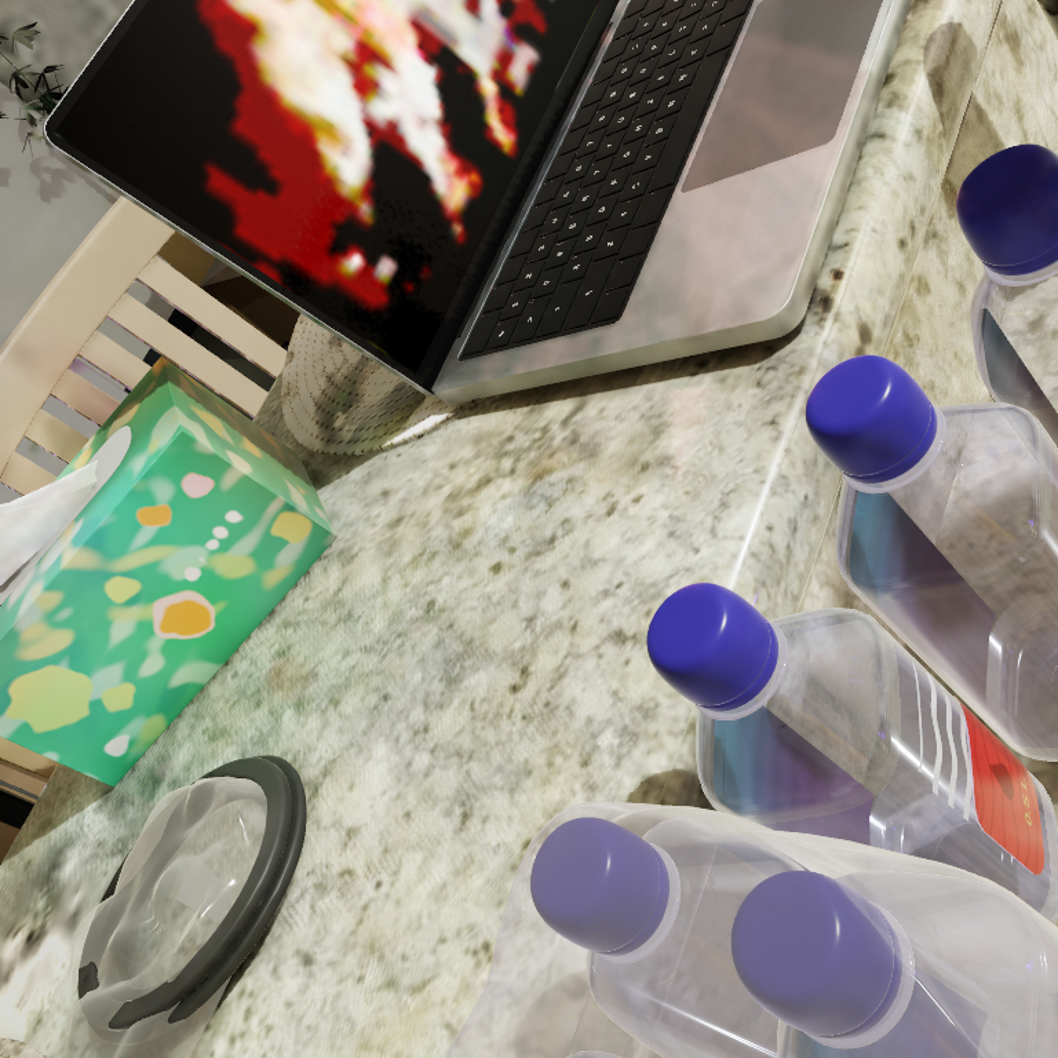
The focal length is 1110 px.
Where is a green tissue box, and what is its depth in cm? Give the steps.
Position in the image: (98, 554)
Edge pixels: (33, 492), (224, 662)
Size in pixels = √((224 − 33)² + (662 − 492)²) = 256 px
True size ≈ 13.3 cm
Depth = focal length × true size ÷ size in pixels = 1110 × 13.3 ÷ 256 = 57.7 cm
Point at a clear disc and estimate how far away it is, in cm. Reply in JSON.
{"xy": [146, 916], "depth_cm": 47.8}
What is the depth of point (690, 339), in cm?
44.3
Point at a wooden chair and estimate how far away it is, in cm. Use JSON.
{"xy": [115, 237], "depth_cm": 102.1}
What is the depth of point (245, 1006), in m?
0.430
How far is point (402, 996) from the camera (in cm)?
37.6
